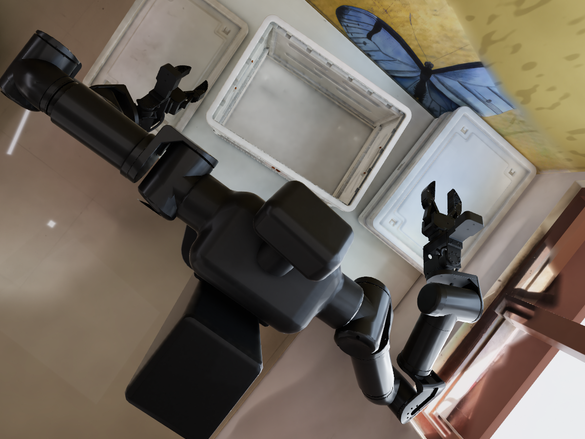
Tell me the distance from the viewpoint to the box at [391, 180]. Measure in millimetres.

1346 millimeters

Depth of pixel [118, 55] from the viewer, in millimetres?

1288 millimeters

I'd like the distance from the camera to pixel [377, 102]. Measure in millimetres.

1181 millimeters

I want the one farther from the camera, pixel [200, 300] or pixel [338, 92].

pixel [338, 92]

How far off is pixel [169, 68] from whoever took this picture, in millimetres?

947 millimeters

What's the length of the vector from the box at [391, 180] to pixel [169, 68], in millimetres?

793 millimeters

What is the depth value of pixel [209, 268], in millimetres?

663 millimeters

